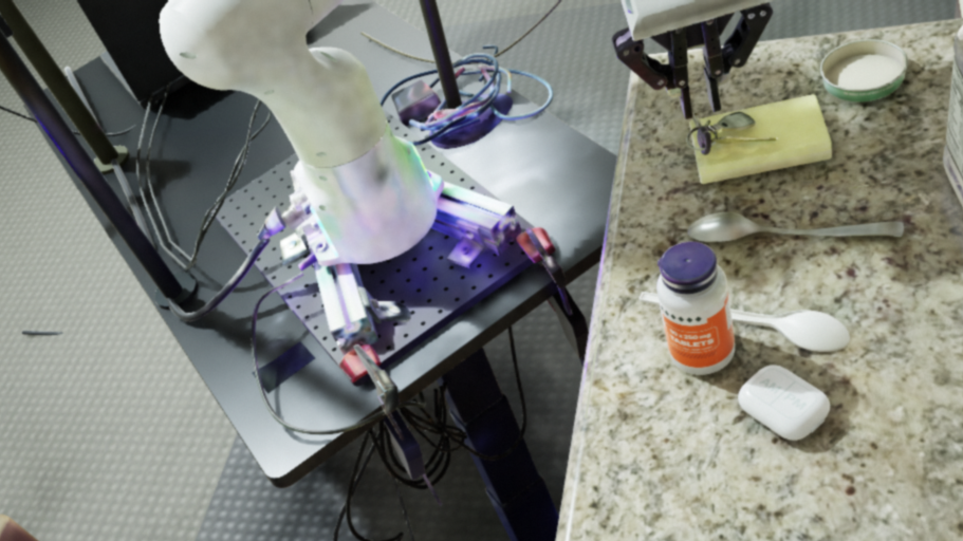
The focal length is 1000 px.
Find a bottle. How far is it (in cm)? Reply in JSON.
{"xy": [705, 316], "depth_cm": 72.6}
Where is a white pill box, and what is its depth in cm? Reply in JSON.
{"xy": [783, 404], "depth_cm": 71.8}
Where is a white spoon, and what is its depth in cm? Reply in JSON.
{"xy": [797, 327], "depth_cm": 76.6}
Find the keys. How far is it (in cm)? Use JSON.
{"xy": [737, 125], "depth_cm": 90.5}
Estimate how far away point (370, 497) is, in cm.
200.0
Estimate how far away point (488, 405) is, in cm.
139.5
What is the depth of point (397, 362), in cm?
119.2
